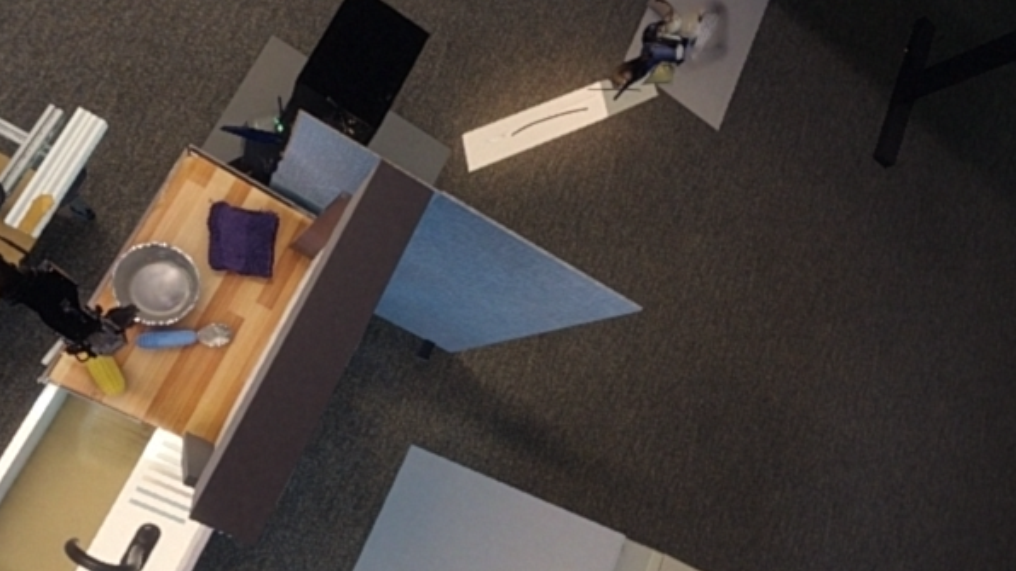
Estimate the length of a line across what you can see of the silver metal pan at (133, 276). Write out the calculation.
Actual span ≈ 11.7 cm
Opposite edges: (126, 253), (186, 313)
Span in the image = √((186 − 126)² + (313 − 253)²) = 85 px
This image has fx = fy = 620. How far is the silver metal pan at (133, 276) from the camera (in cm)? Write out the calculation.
Distance from the camera = focal length × actual span / span in the image = 620 × 11.7 / 85 = 85.3 cm
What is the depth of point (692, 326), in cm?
189.8
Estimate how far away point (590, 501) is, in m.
1.725
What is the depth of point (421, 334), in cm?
155.8
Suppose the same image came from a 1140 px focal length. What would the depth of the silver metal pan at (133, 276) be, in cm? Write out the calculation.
Distance from the camera = focal length × actual span / span in the image = 1140 × 11.7 / 85 = 156.9 cm
